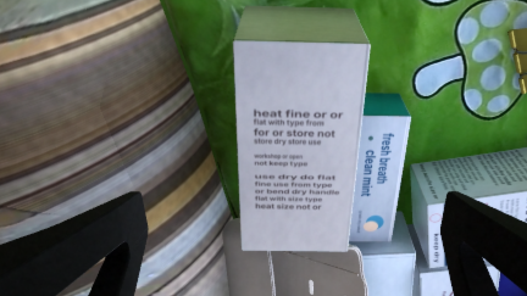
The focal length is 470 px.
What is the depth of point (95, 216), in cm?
10.3
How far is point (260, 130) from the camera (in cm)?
18.2
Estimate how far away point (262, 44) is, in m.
0.164
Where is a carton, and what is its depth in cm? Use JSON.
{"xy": [281, 59], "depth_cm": 16.7}
